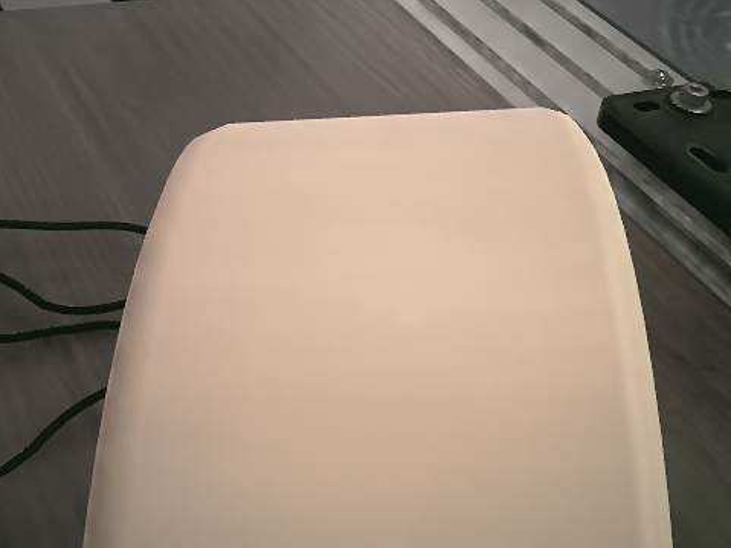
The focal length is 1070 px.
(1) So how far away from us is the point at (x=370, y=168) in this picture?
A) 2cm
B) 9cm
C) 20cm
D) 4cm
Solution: B)
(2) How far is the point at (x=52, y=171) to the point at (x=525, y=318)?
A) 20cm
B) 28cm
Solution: B)
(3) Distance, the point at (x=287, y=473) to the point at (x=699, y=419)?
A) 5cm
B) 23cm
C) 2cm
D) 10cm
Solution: B)
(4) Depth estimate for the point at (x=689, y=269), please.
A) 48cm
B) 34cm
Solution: B)
